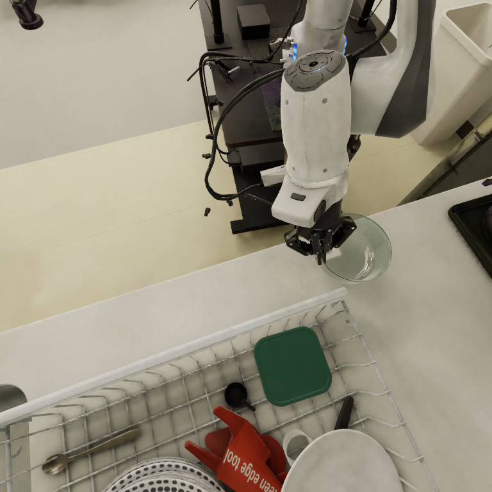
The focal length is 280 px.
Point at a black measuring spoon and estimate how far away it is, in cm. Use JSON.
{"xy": [232, 396], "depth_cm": 51.8}
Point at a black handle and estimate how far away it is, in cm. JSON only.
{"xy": [343, 415], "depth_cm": 50.1}
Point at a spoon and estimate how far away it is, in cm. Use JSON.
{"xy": [130, 435], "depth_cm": 49.1}
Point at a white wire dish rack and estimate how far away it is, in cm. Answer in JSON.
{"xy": [202, 343], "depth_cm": 43.4}
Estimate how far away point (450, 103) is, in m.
1.559
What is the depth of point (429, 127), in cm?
173.6
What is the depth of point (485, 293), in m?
0.610
